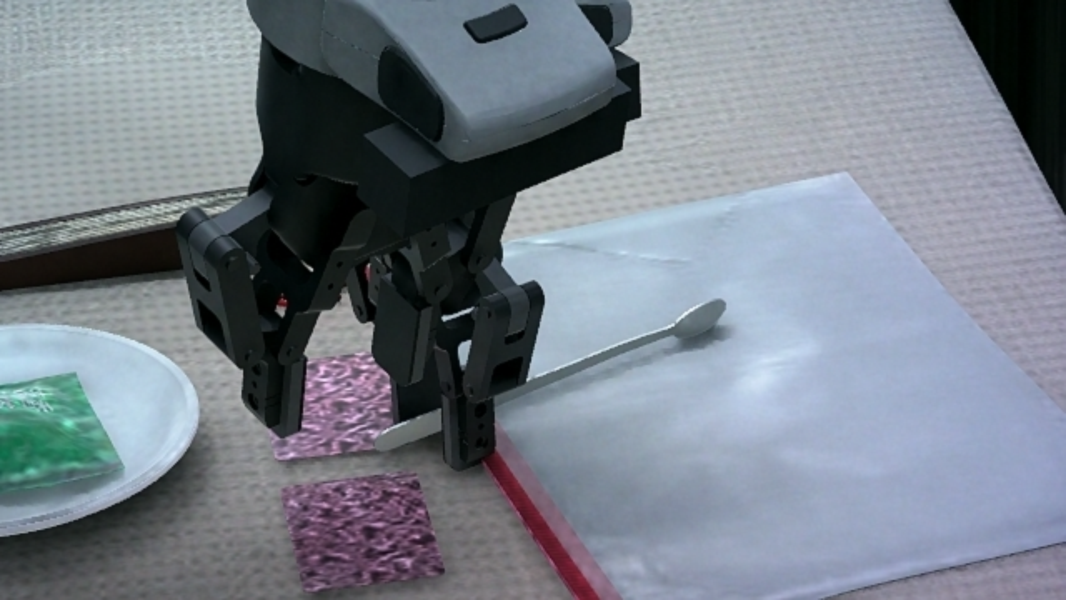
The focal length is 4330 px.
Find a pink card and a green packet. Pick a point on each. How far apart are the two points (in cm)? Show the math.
Pink card: pixel (342, 535), depth ≈ 179.0 cm
Green packet: pixel (80, 447), depth ≈ 184.0 cm
Gap across the image ≈ 11.9 cm
Depth gap = 184.0 − 179.0 = 5.0 cm
Distance = √(gap across the image² + depth gap²) = √(11.9² + 5.0²) = 12.9 cm
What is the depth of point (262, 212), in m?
1.440
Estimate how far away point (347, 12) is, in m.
1.367
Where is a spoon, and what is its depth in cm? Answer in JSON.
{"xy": [692, 322], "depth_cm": 191.2}
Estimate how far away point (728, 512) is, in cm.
178.8
